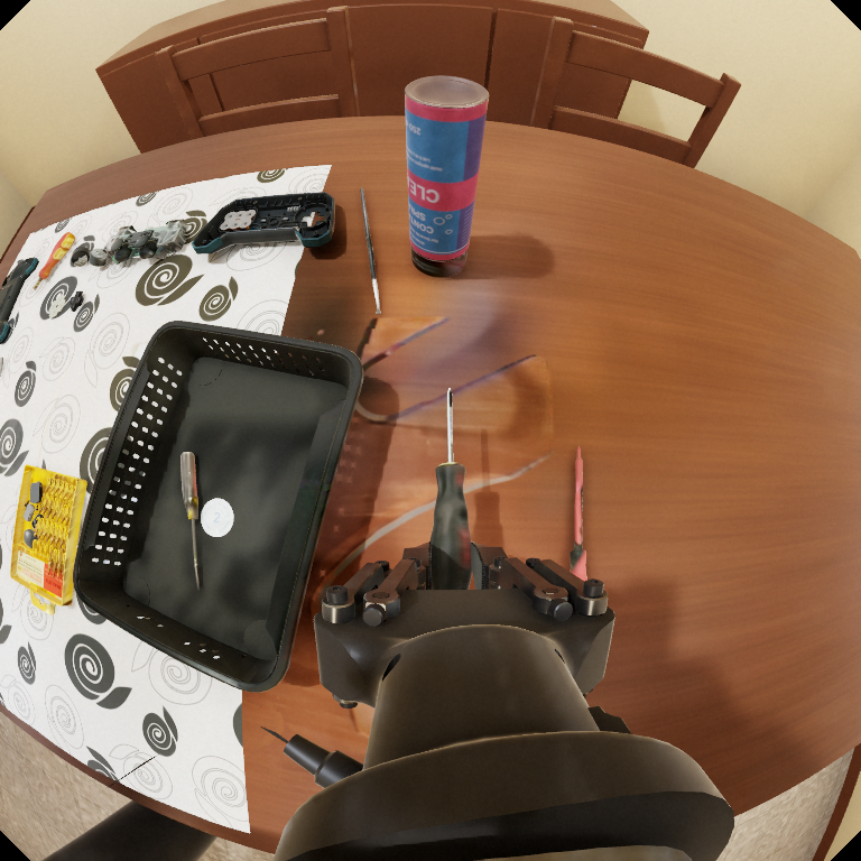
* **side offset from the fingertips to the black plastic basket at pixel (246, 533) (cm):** left: 15.3
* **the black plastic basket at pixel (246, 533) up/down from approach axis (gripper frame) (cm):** down: 1.3
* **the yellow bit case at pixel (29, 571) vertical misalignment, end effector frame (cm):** down: 8.0
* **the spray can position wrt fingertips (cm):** left: 0.7 / up: 24.2 / forward: 1.9
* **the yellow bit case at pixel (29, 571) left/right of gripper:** left
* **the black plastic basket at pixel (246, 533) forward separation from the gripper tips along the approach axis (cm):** 5.6
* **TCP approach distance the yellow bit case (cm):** 2.8
